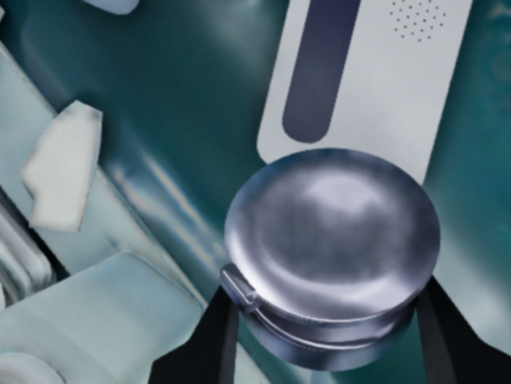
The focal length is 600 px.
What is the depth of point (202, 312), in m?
0.292
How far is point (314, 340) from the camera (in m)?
0.117
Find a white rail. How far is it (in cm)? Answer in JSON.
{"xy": [79, 251], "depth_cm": 29.8}
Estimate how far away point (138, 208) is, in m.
0.301
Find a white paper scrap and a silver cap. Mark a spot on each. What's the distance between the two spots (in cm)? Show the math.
White paper scrap: at (74, 143), depth: about 29.2 cm
Silver cap: at (289, 243), depth: about 11.5 cm
Difference in the image plane: about 11.2 cm
Depth difference = 29.2 - 11.5 = 17.7 cm
Straight-line distance = sqrt(difference in the image plane^2 + depth difference^2) = sqrt(11.2^2 + 17.7^2) = 20.9 cm
